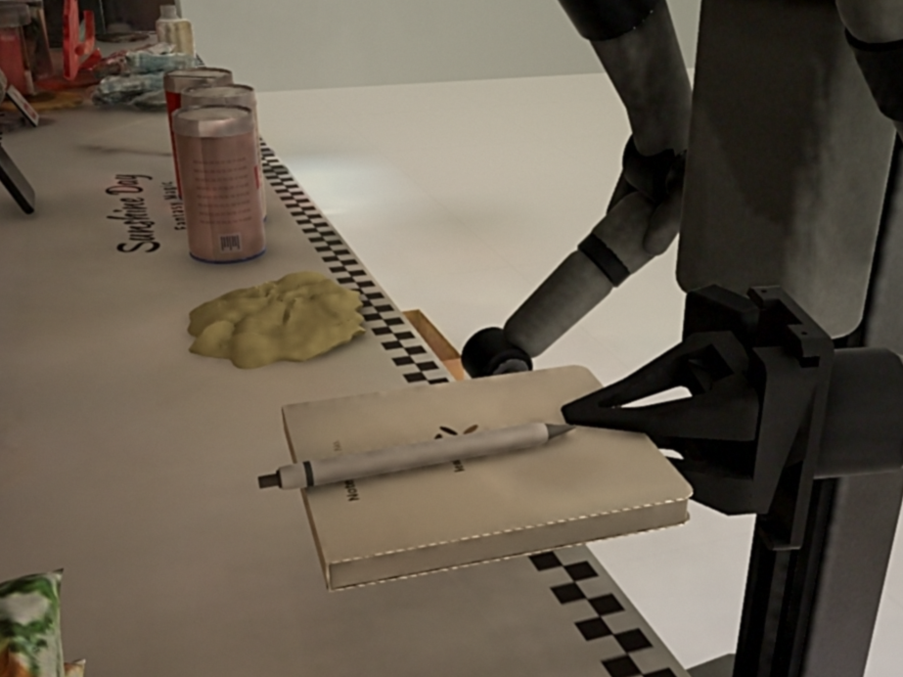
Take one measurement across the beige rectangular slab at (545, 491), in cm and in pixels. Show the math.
Real size ≈ 14.1 cm
Edges: (313, 535), (673, 467)
Size in the image = √((673 − 313)² + (535 − 467)²) = 366 px
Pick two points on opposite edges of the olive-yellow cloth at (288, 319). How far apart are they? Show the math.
Real size ≈ 13.5 cm
Edges: (188, 350), (358, 298)
Size in the image = √((358 − 188)² + (350 − 298)²) = 178 px
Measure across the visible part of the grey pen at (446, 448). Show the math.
Real size ≈ 12.8 cm
Edges: (258, 483), (574, 425)
Size in the image = √((574 − 258)² + (483 − 425)²) = 321 px
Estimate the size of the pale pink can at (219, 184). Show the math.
Real size ≈ 10.5 cm
Edges: (215, 137), (227, 263)
Size in the image = √((227 − 215)² + (263 − 137)²) = 127 px
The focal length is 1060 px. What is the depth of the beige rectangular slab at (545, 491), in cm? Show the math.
Distance = focal length × real size / size in the image = 1060 × 14.1 / 366 = 40.8 cm
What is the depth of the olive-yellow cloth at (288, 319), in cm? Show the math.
Distance = focal length × real size / size in the image = 1060 × 13.5 / 178 = 80.4 cm
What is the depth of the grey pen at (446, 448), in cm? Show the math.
Distance = focal length × real size / size in the image = 1060 × 12.8 / 321 = 42.3 cm
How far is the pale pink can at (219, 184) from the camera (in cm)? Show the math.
Distance = focal length × real size / size in the image = 1060 × 10.5 / 127 = 87.6 cm
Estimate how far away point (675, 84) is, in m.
1.015
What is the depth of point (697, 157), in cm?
91.2
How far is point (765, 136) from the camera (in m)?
0.831
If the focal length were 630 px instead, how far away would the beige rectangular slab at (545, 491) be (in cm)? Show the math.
Distance = focal length × real size / size in the image = 630 × 14.1 / 366 = 24.3 cm
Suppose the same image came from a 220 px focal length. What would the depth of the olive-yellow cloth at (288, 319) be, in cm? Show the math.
Distance = focal length × real size / size in the image = 220 × 13.5 / 178 = 16.7 cm
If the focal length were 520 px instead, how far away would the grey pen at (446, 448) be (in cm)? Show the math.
Distance = focal length × real size / size in the image = 520 × 12.8 / 321 = 20.7 cm
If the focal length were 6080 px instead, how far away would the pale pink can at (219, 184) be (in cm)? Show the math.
Distance = focal length × real size / size in the image = 6080 × 10.5 / 127 = 502.7 cm
